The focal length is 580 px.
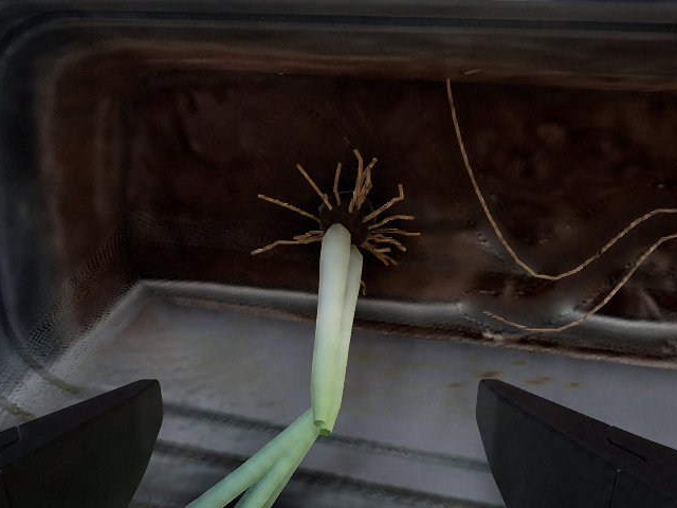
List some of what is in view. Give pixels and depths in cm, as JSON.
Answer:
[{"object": "green onion seedling", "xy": [339, 234], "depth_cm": 17.4}]

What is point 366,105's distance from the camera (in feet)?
0.63

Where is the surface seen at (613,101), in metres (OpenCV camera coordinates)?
(0.085, -0.047, 0.179)

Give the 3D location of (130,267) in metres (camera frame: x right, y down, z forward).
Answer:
(-0.079, 0.005, 0.220)

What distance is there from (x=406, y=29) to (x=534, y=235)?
89 mm

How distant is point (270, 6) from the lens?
0.13m

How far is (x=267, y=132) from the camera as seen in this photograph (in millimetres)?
201

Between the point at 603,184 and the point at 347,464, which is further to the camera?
the point at 603,184

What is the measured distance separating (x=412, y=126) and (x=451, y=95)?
0.055 ft

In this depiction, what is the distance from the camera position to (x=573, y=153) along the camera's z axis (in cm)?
18.4

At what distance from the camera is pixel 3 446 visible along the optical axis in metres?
0.08

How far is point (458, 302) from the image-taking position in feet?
0.66

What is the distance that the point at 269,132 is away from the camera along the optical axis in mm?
201

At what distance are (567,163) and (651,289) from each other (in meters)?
0.05

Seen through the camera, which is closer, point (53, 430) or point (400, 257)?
point (53, 430)

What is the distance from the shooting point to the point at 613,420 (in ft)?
0.55

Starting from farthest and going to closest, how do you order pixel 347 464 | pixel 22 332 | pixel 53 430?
pixel 22 332
pixel 347 464
pixel 53 430

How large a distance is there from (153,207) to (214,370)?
68mm
